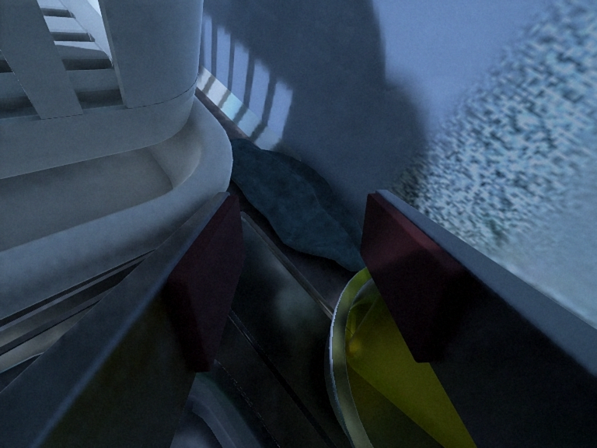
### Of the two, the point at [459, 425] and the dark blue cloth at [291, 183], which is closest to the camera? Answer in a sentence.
Between the point at [459, 425] and the dark blue cloth at [291, 183], the lens is nearest to the point at [459, 425].

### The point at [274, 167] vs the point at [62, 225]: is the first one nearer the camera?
No

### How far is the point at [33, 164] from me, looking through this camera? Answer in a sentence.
In camera coordinates, the point at [33, 164] has a depth of 2.4 inches.

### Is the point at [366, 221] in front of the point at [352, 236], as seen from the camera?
Yes

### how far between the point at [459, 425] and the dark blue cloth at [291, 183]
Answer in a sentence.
Between the point at [459, 425] and the dark blue cloth at [291, 183], the distance is 5.1 inches.

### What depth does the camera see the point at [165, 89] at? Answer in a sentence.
Measured from the camera, the point at [165, 89] is 2.6 inches away.

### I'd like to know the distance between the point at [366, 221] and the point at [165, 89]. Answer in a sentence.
The vector from the point at [366, 221] to the point at [165, 89] has a length of 2.9 inches.

